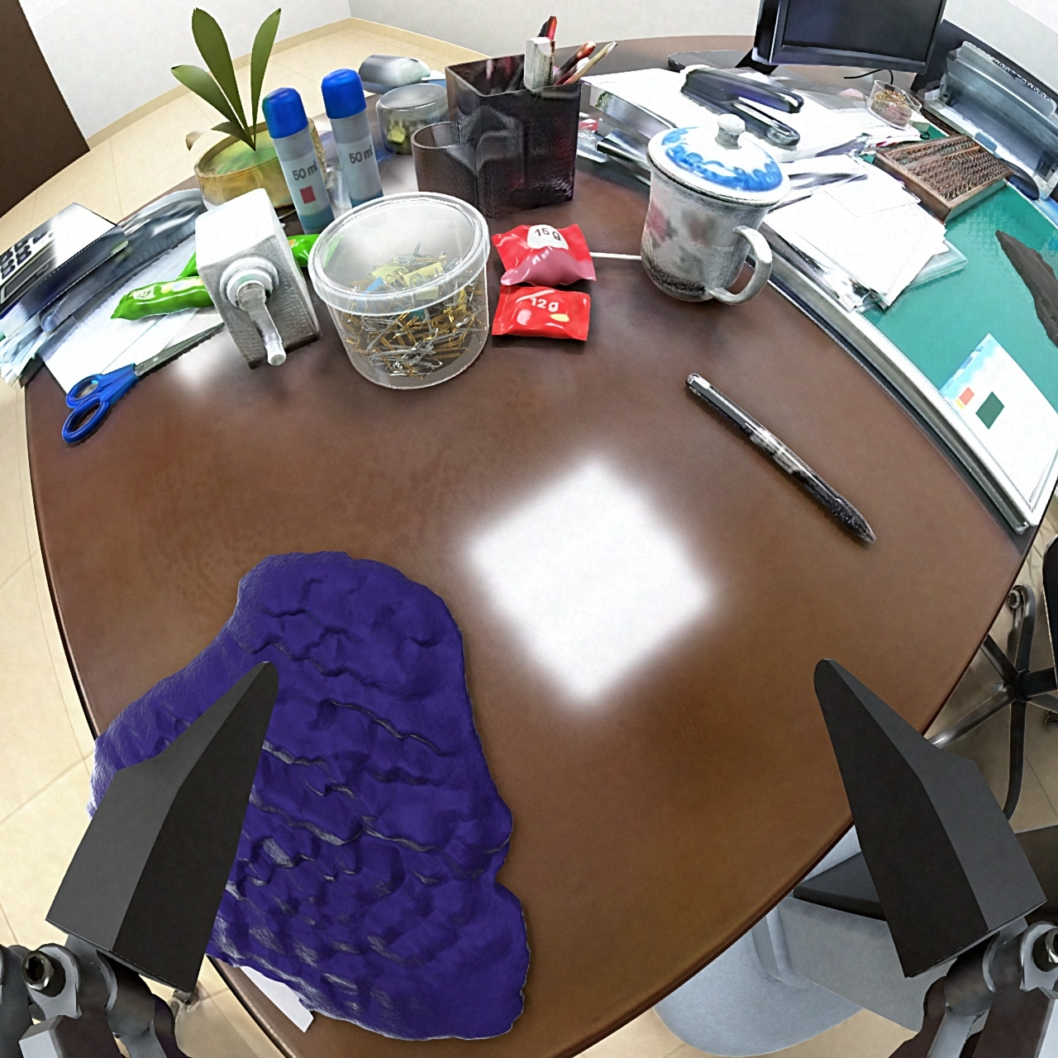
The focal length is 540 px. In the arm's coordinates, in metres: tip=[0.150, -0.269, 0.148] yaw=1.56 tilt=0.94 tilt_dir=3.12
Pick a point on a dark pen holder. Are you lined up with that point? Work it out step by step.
Dark pen holder: pixel (489, 172)
Where the gripper would land if lowered straight down: (534, 695)
Gap right in the image ≈ -0.031 m
Gap up in the image ≈ 0.343 m
Image right, in the arm's axes = (cos(yaw), sin(yaw)) = (cos(1.56), sin(1.56)) = (0.011, 1.000)
Image up, in the arm's axes = (-sin(yaw), cos(yaw)) = (-1.000, 0.011)
Move = gap right · image right + gap up · image up = -0.031 · (0.011, 1.000) + 0.343 · (-1.000, 0.011) = (-0.343, -0.027) m
New position = tip + move = (0.150, -0.269) + (-0.343, -0.027) = (-0.193, -0.296) m
Distance to move = √((-0.343)² + (-0.027)²) = 0.344 m
Lined up (within 0.02 m)? 0.344 ≥ 0.02, so no
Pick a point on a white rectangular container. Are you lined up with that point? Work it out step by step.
White rectangular container: pixel (231, 259)
Where the gripper would land if lowered straight down: (534, 695)
Gap right in the image ≈ -0.166 m
Gap up in the image ≈ 0.207 m
Image right, in the arm's axes = (cos(yaw), sin(yaw)) = (cos(1.56), sin(1.56)) = (0.011, 1.000)
Image up, in the arm's axes = (-sin(yaw), cos(yaw)) = (-1.000, 0.011)
Move = gap right · image right + gap up · image up = -0.166 · (0.011, 1.000) + 0.207 · (-1.000, 0.011) = (-0.209, -0.164) m
New position = tip + move = (0.150, -0.269) + (-0.209, -0.164) = (-0.059, -0.433) m
Distance to move = √((-0.209)² + (-0.164)²) = 0.266 m
Lined up (within 0.02 m)? 0.266 ≥ 0.02, so no
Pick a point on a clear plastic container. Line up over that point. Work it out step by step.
Clear plastic container: pixel (396, 262)
Where the gripper would land if lowered straight down: (534, 695)
Gap right in the image ≈ -0.070 m
Gap up in the image ≈ 0.196 m
Image right, in the arm's axes = (cos(yaw), sin(yaw)) = (cos(1.56), sin(1.56)) = (0.011, 1.000)
Image up, in the arm's axes = (-sin(yaw), cos(yaw)) = (-1.000, 0.011)
Move = gap right · image right + gap up · image up = -0.070 · (0.011, 1.000) + 0.196 · (-1.000, 0.011) = (-0.197, -0.068) m
New position = tip + move = (0.150, -0.269) + (-0.197, -0.068) = (-0.047, -0.337) m
Distance to move = √((-0.197)² + (-0.068)²) = 0.208 m
Lined up already (within 0.02 m)? 0.208 ≥ 0.02, so no
